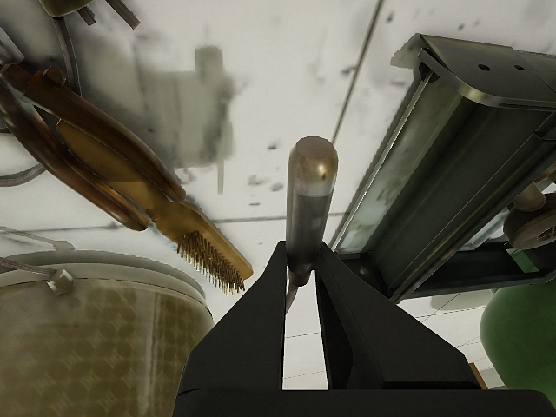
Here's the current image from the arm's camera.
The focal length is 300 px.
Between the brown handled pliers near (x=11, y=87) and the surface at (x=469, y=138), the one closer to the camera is the brown handled pliers near (x=11, y=87).
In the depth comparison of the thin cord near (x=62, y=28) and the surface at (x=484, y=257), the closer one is the thin cord near (x=62, y=28).
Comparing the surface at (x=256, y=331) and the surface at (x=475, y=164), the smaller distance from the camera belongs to the surface at (x=256, y=331).
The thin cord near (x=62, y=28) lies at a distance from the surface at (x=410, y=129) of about 24 centimetres.
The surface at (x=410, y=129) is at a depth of 25 centimetres.
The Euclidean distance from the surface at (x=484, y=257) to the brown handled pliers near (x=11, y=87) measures 54 centimetres.
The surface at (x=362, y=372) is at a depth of 7 centimetres.
